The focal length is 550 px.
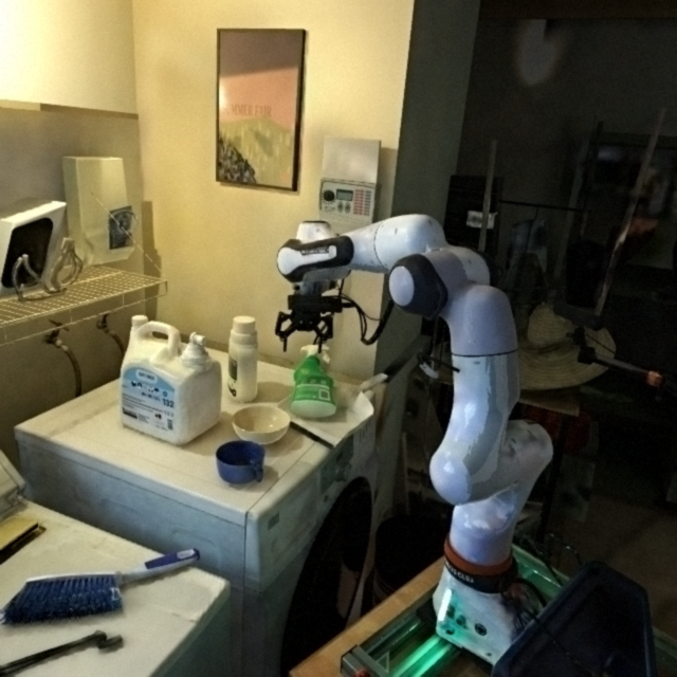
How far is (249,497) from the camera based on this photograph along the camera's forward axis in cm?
114.5

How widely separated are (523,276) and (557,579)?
1248 mm

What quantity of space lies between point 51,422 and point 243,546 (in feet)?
2.001

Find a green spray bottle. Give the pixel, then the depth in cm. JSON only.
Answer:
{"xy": [315, 382], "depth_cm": 150.4}

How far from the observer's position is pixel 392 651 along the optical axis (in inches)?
40.02

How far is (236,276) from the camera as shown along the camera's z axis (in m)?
1.915

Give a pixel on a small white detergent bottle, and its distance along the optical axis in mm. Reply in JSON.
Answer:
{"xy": [239, 383], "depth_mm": 1523}

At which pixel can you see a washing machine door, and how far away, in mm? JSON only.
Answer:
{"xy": [324, 600], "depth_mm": 1410}

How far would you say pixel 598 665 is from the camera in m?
0.822

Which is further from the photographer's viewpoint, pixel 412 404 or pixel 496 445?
pixel 412 404

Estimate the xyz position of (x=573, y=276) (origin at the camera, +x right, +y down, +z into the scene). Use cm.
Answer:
(92.5, -24.3, 217.4)

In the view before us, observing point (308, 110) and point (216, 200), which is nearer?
point (308, 110)

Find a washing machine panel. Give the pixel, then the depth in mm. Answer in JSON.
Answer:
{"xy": [270, 543], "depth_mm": 1142}

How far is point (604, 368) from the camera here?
75.84 inches

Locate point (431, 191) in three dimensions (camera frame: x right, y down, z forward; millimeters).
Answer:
(334, -528, 1995)

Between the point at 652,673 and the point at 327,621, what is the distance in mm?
873

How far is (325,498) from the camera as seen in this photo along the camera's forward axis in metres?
1.336

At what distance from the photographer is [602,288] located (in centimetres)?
215.0

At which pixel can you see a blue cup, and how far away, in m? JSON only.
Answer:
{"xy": [241, 476], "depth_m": 1.170}

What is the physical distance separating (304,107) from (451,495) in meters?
1.239

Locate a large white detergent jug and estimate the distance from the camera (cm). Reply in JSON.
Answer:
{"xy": [144, 405], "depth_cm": 130.9}

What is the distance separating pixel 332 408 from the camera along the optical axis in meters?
1.461

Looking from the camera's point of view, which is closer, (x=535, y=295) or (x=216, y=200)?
(x=216, y=200)
